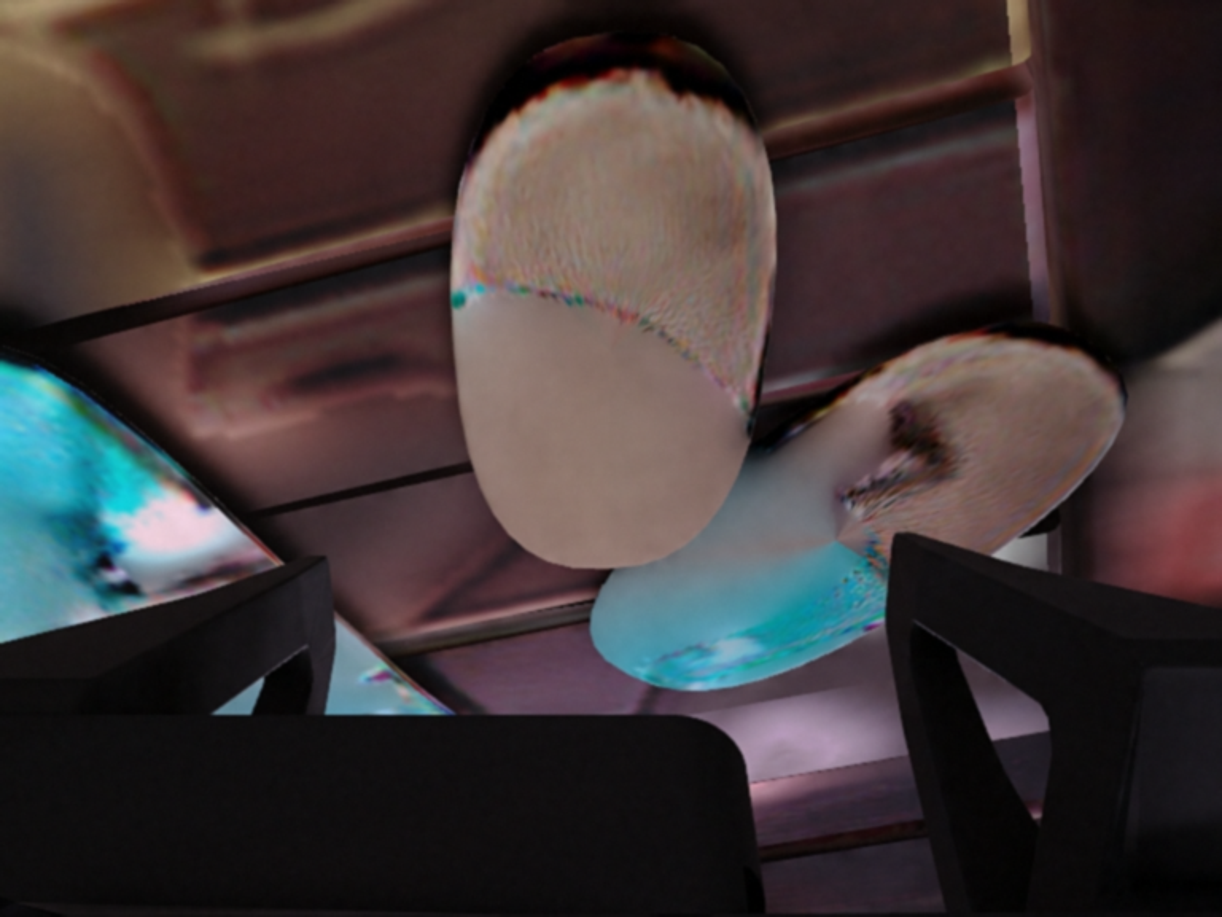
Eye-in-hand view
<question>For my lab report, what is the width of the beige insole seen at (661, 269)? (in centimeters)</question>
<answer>5.8</answer>
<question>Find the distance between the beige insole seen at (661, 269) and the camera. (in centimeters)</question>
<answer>24.2</answer>
